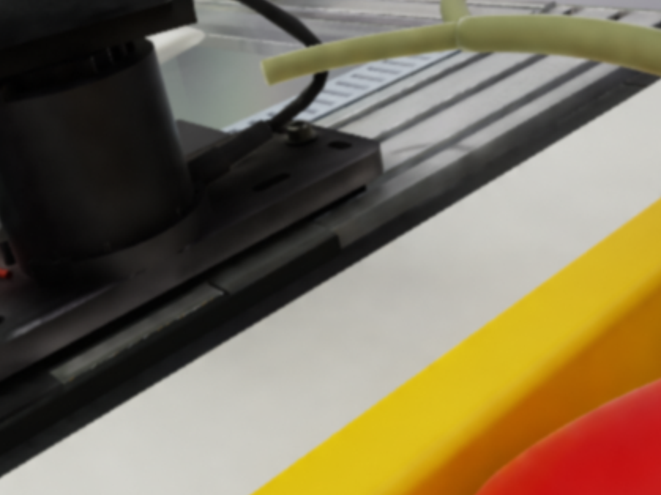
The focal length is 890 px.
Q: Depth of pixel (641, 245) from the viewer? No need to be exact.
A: 13 centimetres
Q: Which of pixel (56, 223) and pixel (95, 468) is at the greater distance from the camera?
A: pixel (56, 223)
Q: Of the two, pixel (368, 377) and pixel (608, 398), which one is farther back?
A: pixel (368, 377)
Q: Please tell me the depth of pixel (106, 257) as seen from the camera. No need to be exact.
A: 27 centimetres
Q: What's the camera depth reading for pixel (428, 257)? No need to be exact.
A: 27 centimetres
